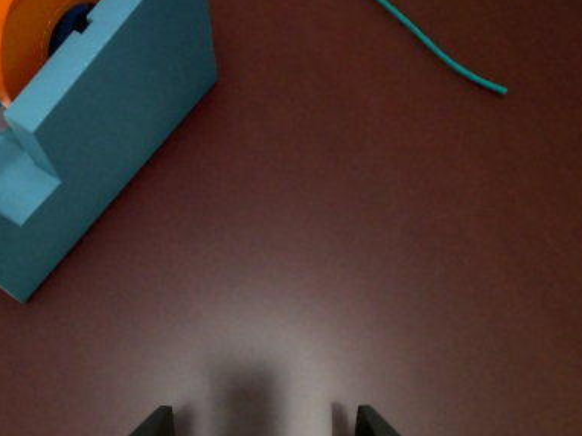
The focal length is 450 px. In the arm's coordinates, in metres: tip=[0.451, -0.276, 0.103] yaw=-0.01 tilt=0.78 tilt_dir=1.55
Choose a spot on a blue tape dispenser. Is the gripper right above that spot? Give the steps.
Blue tape dispenser: pixel (113, 80)
Going straight down, the gripper lands at: (263, 424)
Gap right in the picture ~ -0.046 m
Gap up in the picture ~ 0.095 m
Picture right, in the arm's axes = (cos(yaw), sin(yaw)) = (cos(-0.01), sin(-0.01)) = (1.000, -0.010)
Picture up, in the arm's axes = (-sin(yaw), cos(yaw)) = (0.010, 1.000)
Move = gap right * picture right + gap up * picture up = -0.046 * (1.000, -0.010) + 0.095 * (0.010, 1.000) = (-0.045, 0.095) m
Target = tip + move = (0.451, -0.276) + (-0.045, 0.095) = (0.406, -0.181) m
Distance to move = sqrt((-0.045)**2 + 0.095**2) = 0.105 m
Lined up (within 0.02 m)? 0.105 >= 0.02, so no
